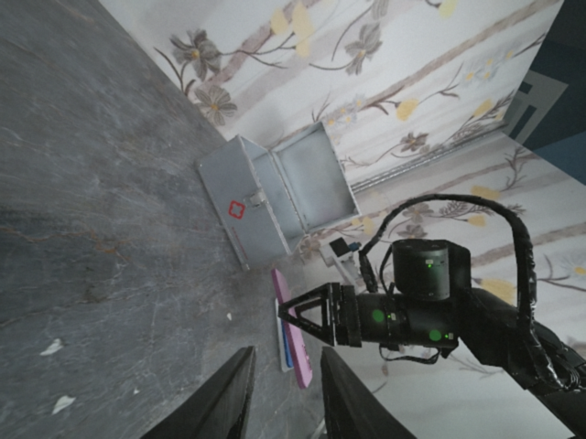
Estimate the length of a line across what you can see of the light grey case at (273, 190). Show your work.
Physical size ≈ 33.3 cm
Opposite edges: (218, 216), (339, 159)
Apparent size = √((339 − 218)² + (216 − 159)²) = 134 px
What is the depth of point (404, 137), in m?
0.699
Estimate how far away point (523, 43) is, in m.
0.504
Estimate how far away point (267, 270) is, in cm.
46.7
